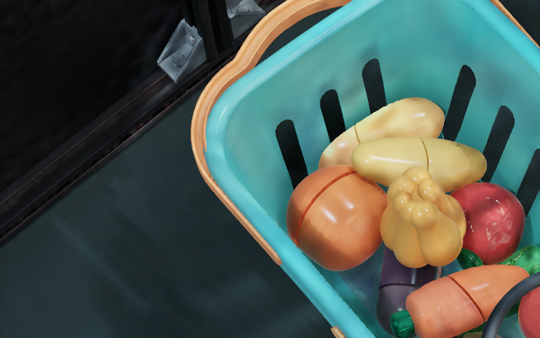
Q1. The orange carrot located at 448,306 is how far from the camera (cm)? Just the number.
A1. 92.1

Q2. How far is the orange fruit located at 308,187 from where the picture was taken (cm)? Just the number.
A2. 96.0

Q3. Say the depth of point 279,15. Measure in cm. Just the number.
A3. 93.4

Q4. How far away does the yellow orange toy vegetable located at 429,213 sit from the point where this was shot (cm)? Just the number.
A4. 91.2

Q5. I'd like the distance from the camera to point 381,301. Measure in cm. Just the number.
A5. 96.0

